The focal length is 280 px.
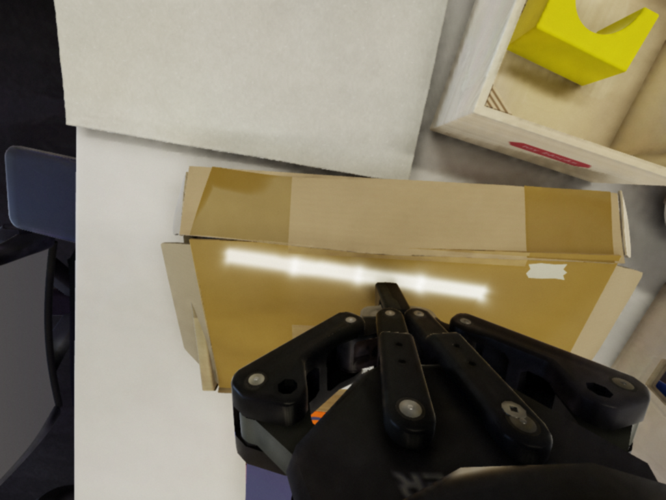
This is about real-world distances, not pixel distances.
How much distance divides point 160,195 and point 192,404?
0.191 meters

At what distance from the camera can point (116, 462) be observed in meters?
0.280

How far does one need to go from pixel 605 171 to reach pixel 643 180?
20 mm

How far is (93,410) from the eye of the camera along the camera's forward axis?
262 millimetres

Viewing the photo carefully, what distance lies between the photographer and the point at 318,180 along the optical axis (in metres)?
0.165

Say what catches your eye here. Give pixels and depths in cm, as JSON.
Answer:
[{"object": "yellow block", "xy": [576, 55], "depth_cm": 16.2}]

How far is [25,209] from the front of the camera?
341 mm

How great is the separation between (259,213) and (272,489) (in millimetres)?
228

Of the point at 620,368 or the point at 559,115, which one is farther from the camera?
the point at 620,368

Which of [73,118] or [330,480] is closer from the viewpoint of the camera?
[330,480]

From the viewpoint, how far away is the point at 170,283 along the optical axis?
0.192 meters

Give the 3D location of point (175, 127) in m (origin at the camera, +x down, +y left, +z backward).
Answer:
(-0.080, 0.103, -0.184)

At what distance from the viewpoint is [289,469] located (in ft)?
0.214

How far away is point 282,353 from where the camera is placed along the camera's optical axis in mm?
95

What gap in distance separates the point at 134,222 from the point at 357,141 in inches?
6.99

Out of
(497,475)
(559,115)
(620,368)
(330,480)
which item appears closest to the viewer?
(497,475)

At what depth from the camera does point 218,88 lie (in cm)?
17.8

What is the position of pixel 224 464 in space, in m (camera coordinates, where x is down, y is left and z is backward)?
(0.215, 0.109, -0.282)
